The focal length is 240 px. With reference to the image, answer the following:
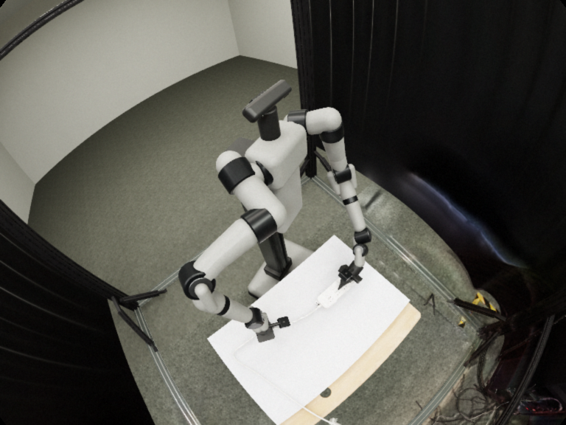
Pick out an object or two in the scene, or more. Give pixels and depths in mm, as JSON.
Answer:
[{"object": "white power strip", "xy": [327, 302], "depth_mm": 980}]

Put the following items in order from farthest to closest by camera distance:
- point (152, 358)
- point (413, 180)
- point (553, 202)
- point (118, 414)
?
1. point (413, 180)
2. point (152, 358)
3. point (118, 414)
4. point (553, 202)

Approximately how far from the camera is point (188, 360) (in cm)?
143.9

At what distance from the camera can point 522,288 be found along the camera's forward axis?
1.090 m

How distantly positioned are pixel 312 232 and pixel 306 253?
1.127 ft

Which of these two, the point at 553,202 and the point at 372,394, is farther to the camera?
the point at 372,394

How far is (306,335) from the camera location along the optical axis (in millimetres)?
934

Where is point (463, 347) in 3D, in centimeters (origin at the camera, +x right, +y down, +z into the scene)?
(133.4, 99.7, 121.9)

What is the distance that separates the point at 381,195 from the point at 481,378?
1836 millimetres

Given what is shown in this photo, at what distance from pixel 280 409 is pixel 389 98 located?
6.642 ft

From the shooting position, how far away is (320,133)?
75.3cm

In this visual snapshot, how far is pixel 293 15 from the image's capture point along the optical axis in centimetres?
115.0

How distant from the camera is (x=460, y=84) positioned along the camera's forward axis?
103.8 cm

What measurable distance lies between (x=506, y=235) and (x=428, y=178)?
78.0 cm

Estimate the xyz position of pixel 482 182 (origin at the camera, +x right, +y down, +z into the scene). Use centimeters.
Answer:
(134.4, -20.1, 122.3)

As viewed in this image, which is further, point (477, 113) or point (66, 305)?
point (66, 305)

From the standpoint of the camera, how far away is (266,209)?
0.603 metres

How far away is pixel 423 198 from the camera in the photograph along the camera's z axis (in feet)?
5.962
